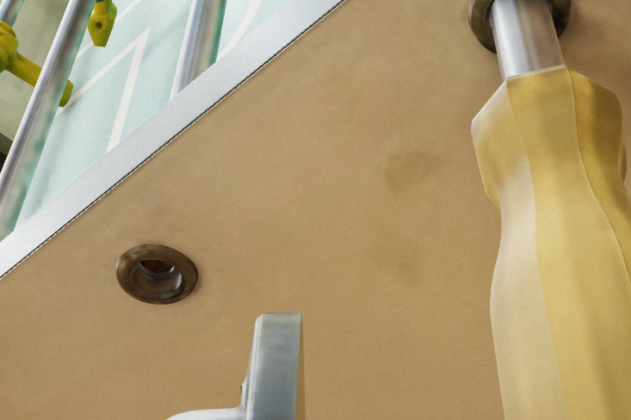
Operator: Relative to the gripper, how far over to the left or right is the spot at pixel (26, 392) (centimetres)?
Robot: Left 15.1 cm.
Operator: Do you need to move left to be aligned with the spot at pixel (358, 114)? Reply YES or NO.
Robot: YES.
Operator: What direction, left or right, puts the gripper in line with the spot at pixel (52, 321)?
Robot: Left.
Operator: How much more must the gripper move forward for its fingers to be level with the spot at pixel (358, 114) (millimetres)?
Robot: About 137 mm.
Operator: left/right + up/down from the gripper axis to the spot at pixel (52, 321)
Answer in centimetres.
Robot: Left 13.3 cm, down 7.7 cm.
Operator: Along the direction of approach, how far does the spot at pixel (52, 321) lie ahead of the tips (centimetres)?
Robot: About 17.3 cm.
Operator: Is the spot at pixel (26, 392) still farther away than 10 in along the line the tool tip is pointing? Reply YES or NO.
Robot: NO.
